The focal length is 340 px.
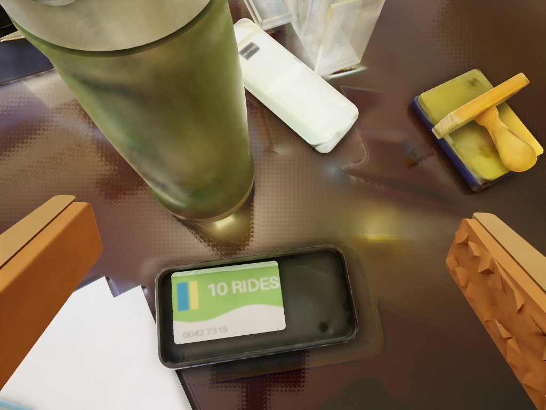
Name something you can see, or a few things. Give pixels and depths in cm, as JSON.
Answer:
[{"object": "travel card", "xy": [210, 305], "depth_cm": 25.6}, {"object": "black container", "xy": [314, 280], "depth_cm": 26.9}, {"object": "rubber stamp", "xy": [527, 157], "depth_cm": 26.7}]

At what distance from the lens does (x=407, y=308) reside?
26.7 centimetres

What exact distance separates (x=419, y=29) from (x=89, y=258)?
1.279 feet

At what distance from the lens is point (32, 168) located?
290 mm

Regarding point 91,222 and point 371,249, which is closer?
point 91,222

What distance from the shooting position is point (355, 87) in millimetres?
325

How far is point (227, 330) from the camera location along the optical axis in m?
0.252

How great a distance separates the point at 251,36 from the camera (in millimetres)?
313

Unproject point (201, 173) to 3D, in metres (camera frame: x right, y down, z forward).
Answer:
(-0.039, -0.018, 0.186)

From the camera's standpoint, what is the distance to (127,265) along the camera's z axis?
0.269 metres

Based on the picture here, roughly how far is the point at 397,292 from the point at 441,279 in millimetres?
39

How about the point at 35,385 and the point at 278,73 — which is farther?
the point at 278,73

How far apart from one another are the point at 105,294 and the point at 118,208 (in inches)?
2.75

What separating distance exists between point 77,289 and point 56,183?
0.094 meters

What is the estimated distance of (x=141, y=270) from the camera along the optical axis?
26.9 centimetres

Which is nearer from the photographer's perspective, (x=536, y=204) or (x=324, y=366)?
(x=324, y=366)

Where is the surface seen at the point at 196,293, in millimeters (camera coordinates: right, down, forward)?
(-59, 68, 258)

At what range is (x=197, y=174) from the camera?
0.606 ft
